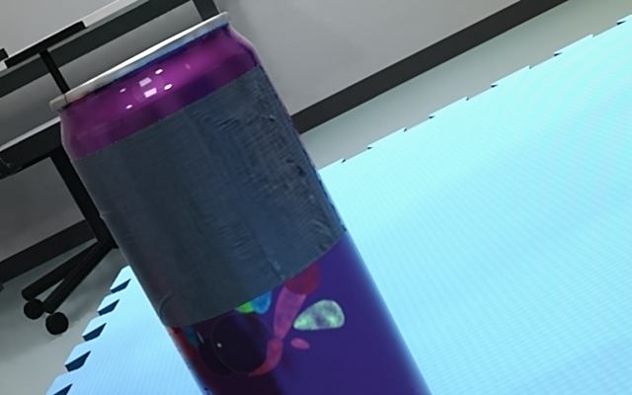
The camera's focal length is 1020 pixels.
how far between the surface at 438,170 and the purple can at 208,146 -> 421 mm
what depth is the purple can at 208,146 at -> 252 mm
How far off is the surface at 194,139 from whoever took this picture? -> 251 mm
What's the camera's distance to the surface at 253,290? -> 258 mm
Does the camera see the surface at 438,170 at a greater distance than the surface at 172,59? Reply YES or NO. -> YES
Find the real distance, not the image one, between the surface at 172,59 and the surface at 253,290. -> 61 mm
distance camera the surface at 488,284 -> 423 mm
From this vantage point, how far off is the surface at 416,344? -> 401 mm
